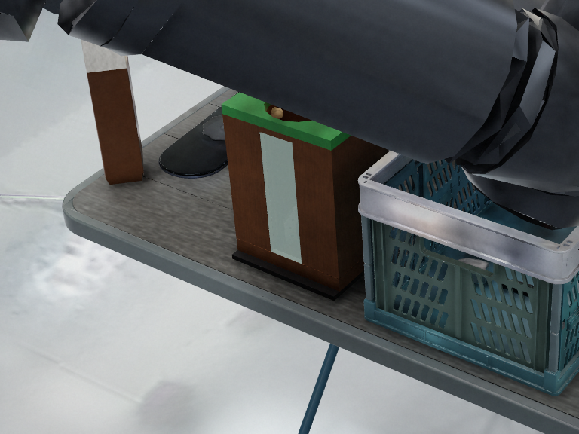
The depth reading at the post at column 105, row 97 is 1332 mm.
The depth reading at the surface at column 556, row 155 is 546 mm.
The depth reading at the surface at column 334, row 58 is 493 mm.
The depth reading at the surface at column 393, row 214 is 1084 mm.
